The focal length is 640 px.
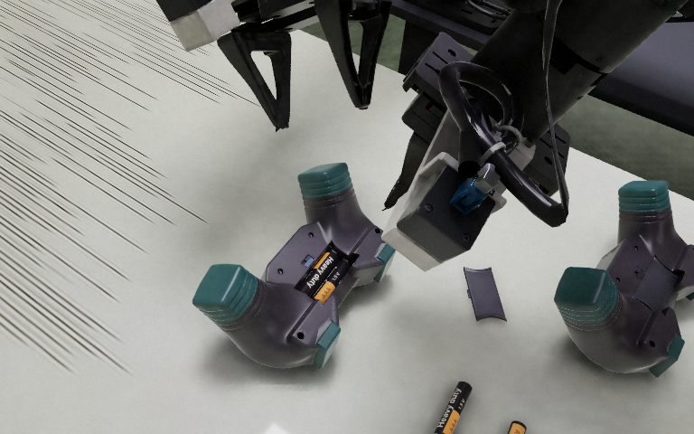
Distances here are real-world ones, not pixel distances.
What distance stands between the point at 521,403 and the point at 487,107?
0.203m

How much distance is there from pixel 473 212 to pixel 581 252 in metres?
0.274

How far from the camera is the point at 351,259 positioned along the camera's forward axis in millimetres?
456

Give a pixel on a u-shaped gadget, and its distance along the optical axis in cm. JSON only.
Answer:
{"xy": [284, 310], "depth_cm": 40.8}

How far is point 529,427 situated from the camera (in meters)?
0.406

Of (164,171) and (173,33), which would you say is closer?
(164,171)

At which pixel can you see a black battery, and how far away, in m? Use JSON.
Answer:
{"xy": [460, 390], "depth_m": 0.410}

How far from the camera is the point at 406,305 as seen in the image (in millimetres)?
468

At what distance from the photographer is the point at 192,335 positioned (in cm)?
43.4

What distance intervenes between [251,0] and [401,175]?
0.179 metres

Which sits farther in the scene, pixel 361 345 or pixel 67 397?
pixel 361 345

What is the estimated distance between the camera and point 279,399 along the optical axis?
406 mm

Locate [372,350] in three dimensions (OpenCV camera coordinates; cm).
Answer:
(1.8, 9.1, 43.8)

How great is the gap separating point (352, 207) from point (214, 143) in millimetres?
178

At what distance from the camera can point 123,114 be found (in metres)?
0.601

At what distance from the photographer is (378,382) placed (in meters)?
0.421

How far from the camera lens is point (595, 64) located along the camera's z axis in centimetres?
30.3

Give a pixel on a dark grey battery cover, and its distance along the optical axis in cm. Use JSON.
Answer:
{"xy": [662, 279], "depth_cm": 46.1}

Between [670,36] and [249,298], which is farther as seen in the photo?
[670,36]

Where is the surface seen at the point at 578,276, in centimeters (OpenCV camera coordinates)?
(15.1, 3.8, 41.6)
